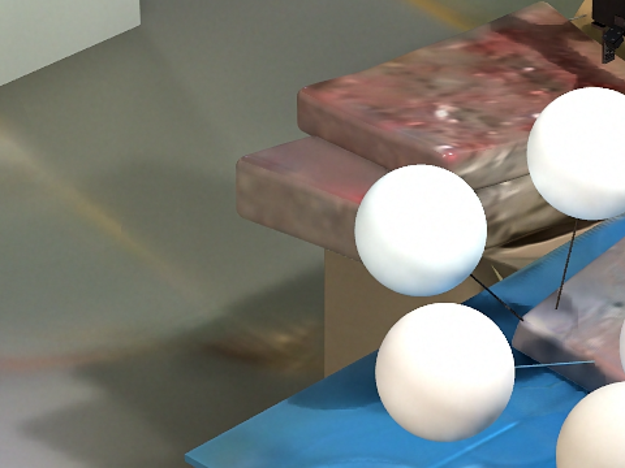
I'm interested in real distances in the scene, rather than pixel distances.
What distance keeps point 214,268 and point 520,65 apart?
3.793ft

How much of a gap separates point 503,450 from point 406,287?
0.930 ft

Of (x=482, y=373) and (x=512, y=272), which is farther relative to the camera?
(x=512, y=272)

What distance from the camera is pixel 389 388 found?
13.447ft

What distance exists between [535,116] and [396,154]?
0.802ft

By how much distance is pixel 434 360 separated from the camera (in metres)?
4.06

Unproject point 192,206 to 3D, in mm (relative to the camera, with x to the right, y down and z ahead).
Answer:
(-250, -58, 6208)

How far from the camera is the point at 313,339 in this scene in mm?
5803

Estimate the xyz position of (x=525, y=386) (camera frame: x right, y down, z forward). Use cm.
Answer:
(32.3, 23.2, 452.0)

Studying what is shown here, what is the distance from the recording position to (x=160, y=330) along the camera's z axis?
19.124ft

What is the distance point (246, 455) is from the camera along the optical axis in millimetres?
4376

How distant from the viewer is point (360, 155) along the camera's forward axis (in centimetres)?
493.5

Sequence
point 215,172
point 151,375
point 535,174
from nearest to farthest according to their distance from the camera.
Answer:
point 535,174
point 151,375
point 215,172

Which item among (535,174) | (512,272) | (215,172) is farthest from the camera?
(215,172)

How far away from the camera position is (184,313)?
5877 millimetres

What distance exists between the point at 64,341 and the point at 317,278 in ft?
1.76

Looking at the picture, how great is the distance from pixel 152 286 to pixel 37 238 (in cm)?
30.1

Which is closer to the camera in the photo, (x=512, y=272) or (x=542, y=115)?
(x=542, y=115)

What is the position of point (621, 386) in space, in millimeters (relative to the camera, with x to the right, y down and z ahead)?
(397, 197, 3830)

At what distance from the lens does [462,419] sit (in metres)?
4.08

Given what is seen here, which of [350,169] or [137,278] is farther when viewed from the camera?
[137,278]

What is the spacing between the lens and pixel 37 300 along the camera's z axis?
5916 mm

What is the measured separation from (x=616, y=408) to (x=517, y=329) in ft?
2.62
